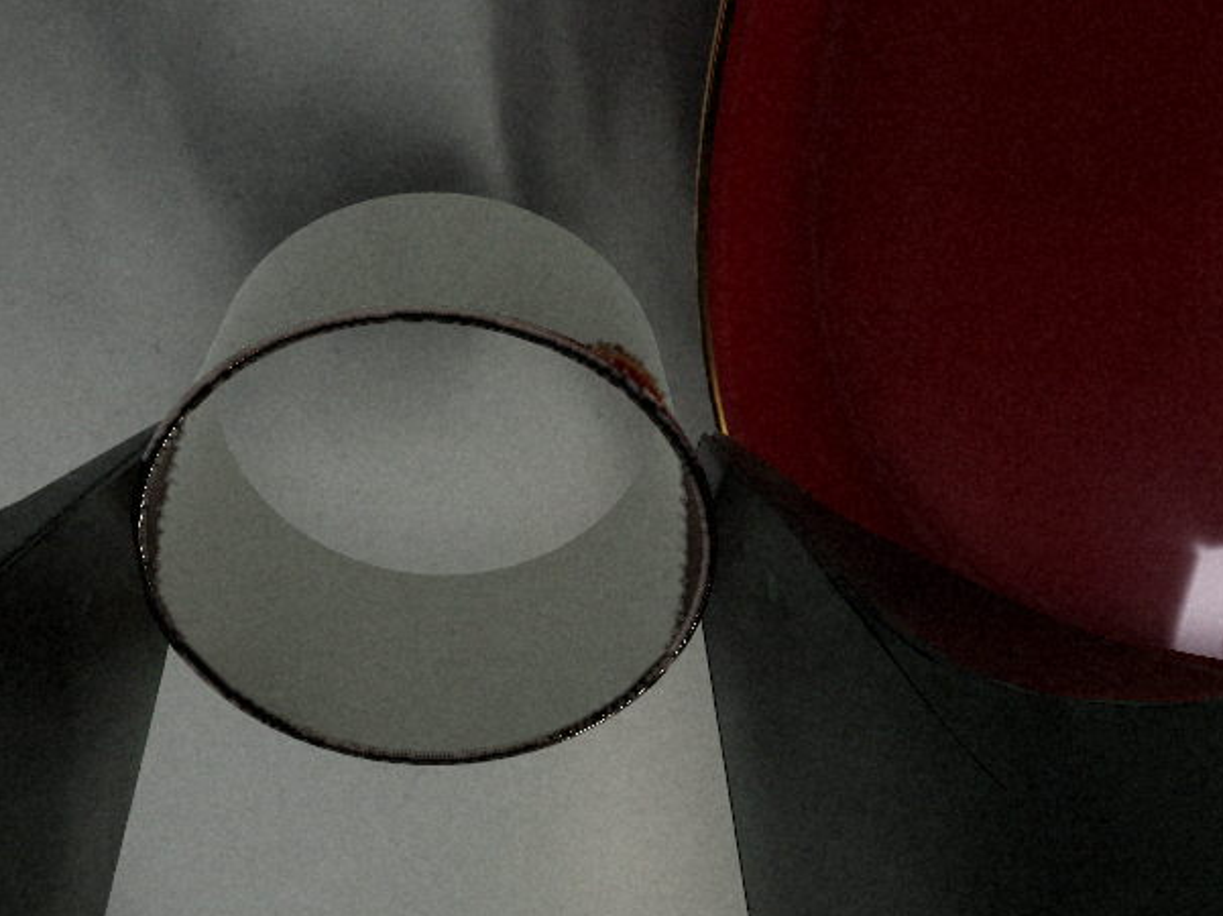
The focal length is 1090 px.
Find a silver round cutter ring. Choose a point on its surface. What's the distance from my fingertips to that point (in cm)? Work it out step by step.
Where the fingertips would meet: pixel (432, 418), depth ≈ 14.3 cm
Silver round cutter ring: pixel (230, 581), depth ≈ 15.0 cm
Ahead = object depth - fingertip depth = 15.0 - 14.3 = 0.7 cm
Right of the fingertips ≈ -2.8 cm
Down from the fingertips ≈ 2.2 cm
Straight-line distance = √(ahead² + right² + down²) = √(0.7² + (-2.8)² + 2.2²) = 3.6 cm
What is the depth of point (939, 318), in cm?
17.9
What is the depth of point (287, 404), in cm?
19.1
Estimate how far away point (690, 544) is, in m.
0.133
